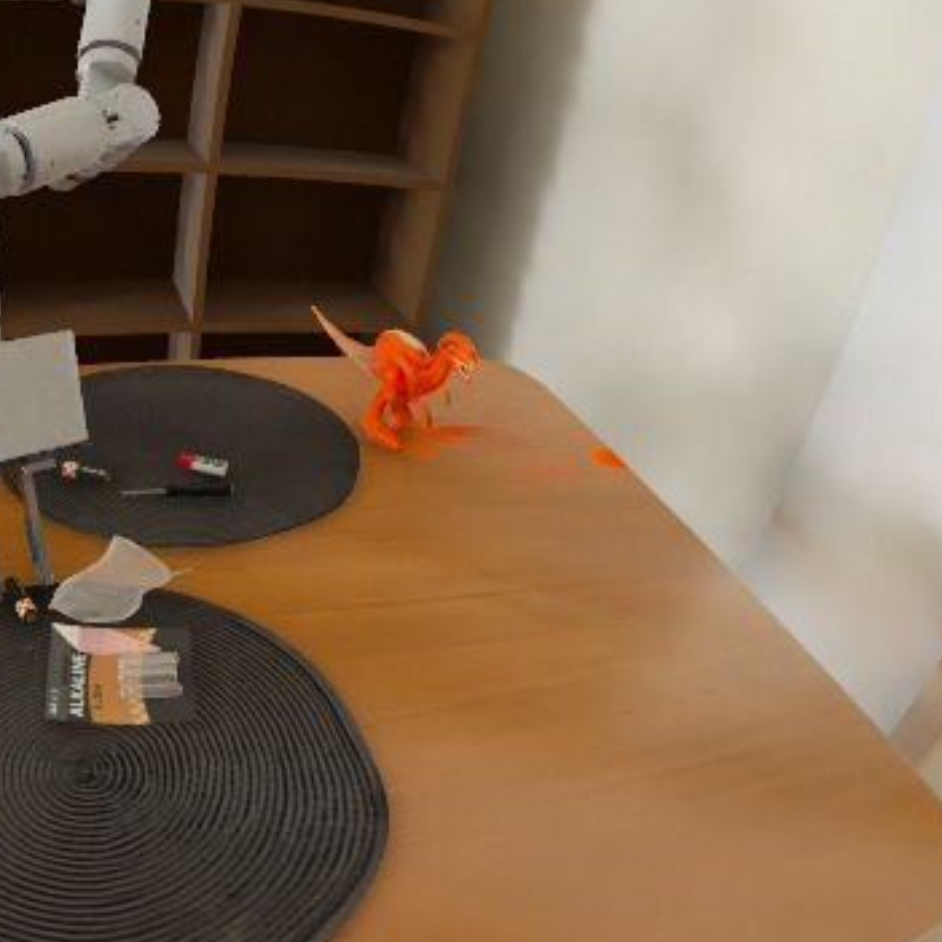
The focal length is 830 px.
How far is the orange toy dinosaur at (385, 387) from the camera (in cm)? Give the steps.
True span ≈ 12.8 cm
Edge pixels: (376, 442), (396, 330)
Span in the image = √((396 - 376)² + (442 - 330)²) = 114 px
Depth = focal length × true span / span in the image = 830 × 12.8 / 114 = 93.2 cm
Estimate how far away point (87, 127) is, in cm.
62.9
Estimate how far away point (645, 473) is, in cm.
199.6
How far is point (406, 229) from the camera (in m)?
2.17
